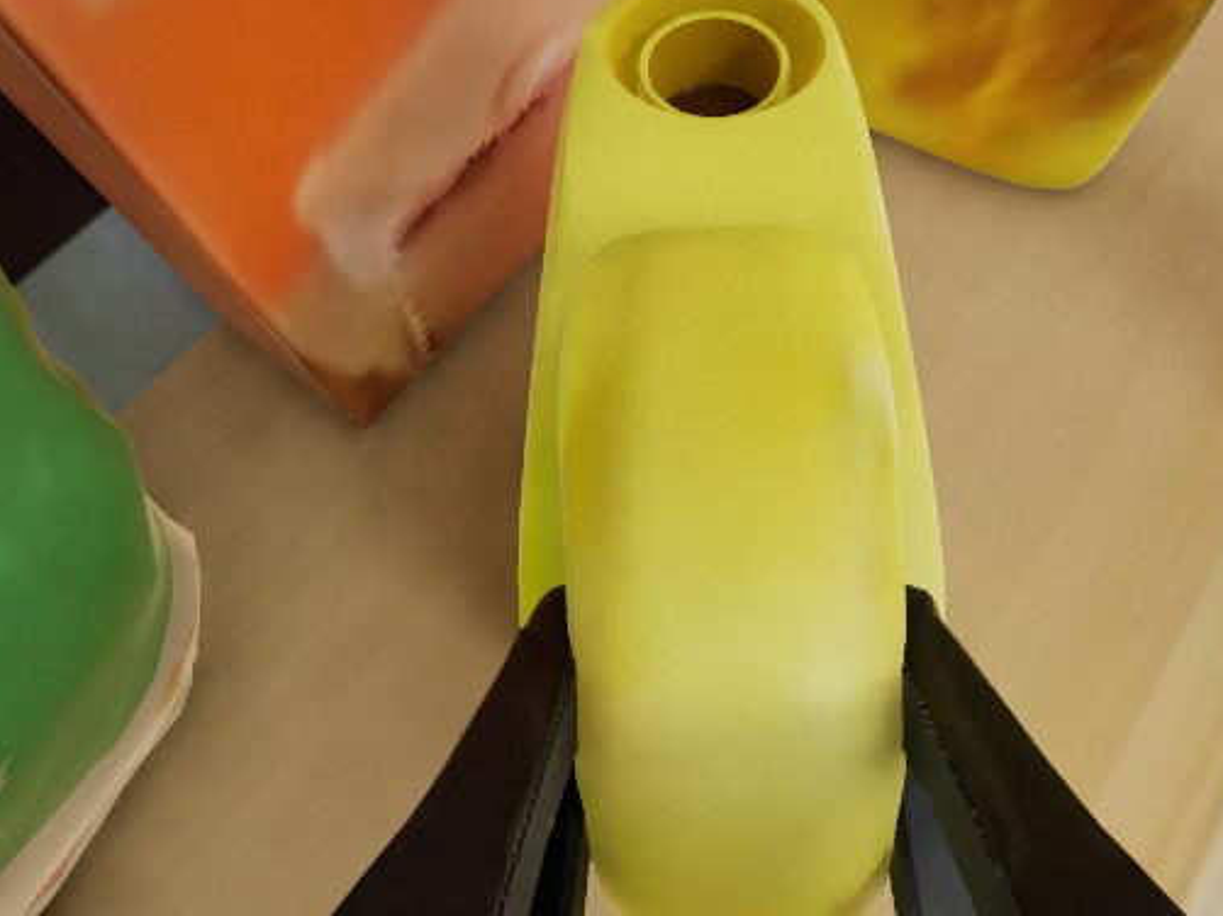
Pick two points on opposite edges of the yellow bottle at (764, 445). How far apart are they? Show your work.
Physical size ≈ 5.5 cm
Opposite edges: (526, 445), (927, 445)
Size in the image = 927 − 526 = 401 px
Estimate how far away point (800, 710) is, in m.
0.079
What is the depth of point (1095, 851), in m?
0.062
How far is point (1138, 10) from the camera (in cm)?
29.2
